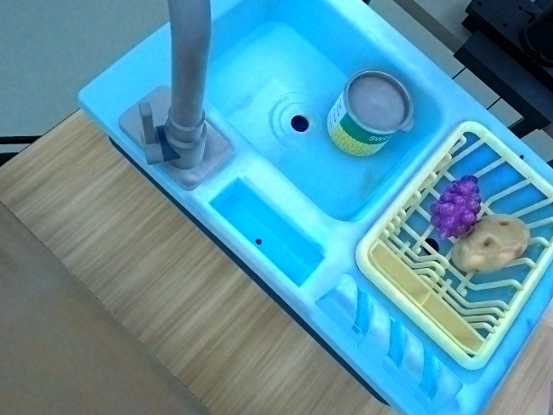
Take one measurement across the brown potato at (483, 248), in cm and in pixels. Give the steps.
Physical span ≈ 6.8 cm
Opposite edges: (457, 267), (522, 221)
Span in the image = √((522 − 457)² + (267 − 221)²) = 80 px
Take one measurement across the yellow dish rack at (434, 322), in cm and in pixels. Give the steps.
Physical span ≈ 13.0 cm
Opposite edges: (404, 188), (530, 295)
Span in the image = √((530 − 404)² + (295 − 188)²) = 165 px
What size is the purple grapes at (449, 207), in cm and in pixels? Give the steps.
Physical span ≈ 4.2 cm
Opposite edges: (430, 211), (480, 202)
Span in the image = √((480 − 430)² + (211 − 202)²) = 51 px
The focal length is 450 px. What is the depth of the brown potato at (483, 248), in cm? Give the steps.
Distance from the camera = focal length × physical span ÷ span in the image = 450 × 6.8 ÷ 80 = 38.2 cm
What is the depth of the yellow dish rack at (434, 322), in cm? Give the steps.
Distance from the camera = focal length × physical span ÷ span in the image = 450 × 13.0 ÷ 165 = 35.5 cm
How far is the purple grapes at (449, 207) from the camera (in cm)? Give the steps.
Distance from the camera = focal length × physical span ÷ span in the image = 450 × 4.2 ÷ 51 = 37.1 cm
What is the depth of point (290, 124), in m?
0.446
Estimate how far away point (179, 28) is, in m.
0.203
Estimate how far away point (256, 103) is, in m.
0.443
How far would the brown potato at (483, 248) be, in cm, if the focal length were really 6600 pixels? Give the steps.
Distance from the camera = focal length × physical span ÷ span in the image = 6600 × 6.8 ÷ 80 = 561.0 cm
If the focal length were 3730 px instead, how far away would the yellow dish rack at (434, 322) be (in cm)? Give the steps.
Distance from the camera = focal length × physical span ÷ span in the image = 3730 × 13.0 ÷ 165 = 293.9 cm
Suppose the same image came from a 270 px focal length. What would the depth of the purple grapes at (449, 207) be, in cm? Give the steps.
Distance from the camera = focal length × physical span ÷ span in the image = 270 × 4.2 ÷ 51 = 22.2 cm
